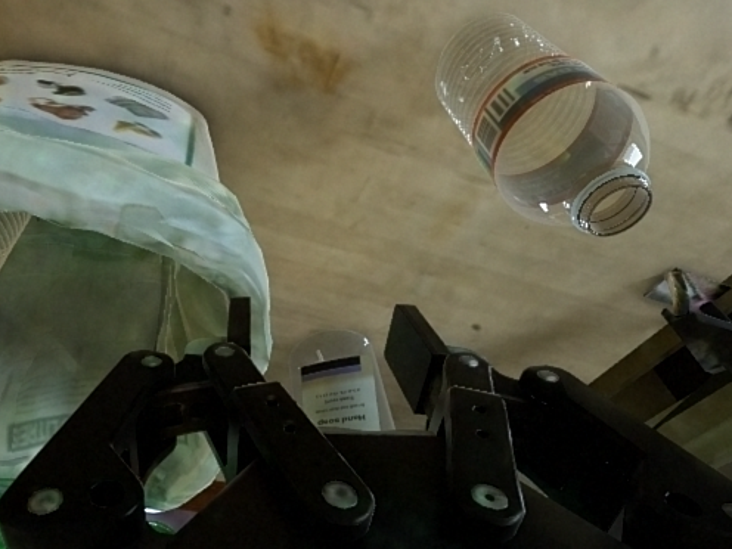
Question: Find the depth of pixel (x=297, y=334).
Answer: 50.9 cm

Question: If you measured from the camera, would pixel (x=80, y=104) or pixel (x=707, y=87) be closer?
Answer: pixel (x=80, y=104)

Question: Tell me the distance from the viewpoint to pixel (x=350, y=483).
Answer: 7.8 cm

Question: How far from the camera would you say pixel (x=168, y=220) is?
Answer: 18.7 cm

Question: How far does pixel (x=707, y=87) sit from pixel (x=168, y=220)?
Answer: 40.9 cm

